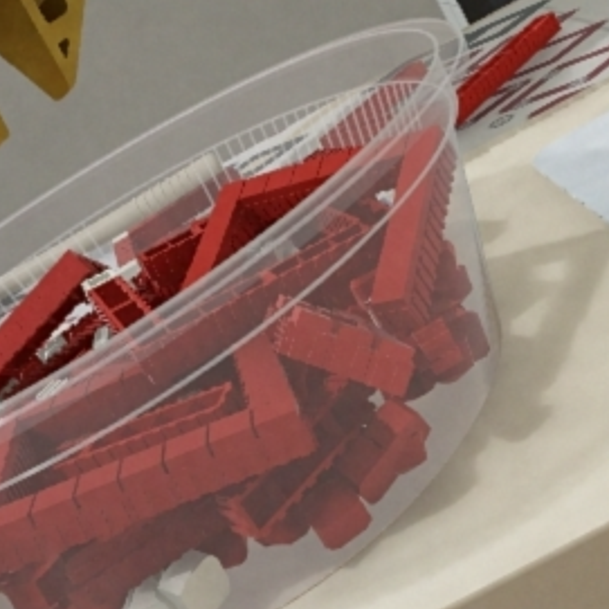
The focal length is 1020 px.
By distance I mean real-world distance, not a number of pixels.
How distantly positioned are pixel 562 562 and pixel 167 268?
4.74 inches

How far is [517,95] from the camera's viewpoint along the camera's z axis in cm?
35.2

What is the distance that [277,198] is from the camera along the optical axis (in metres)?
0.227

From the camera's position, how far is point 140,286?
27.2cm

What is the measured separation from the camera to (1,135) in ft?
1.045

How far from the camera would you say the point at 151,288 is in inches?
10.04

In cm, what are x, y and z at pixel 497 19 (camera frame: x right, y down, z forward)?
(8.9, -13.2, 46.8)

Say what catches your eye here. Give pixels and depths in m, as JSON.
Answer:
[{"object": "clear plastic container", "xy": [313, 329], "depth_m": 0.153}]

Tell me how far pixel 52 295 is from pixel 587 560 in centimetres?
13.9

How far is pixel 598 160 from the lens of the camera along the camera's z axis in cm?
26.6

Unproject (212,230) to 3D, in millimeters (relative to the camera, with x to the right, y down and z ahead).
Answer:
(-21, -17, 227)

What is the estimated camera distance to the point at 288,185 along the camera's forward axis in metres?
0.223

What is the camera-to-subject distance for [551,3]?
440mm
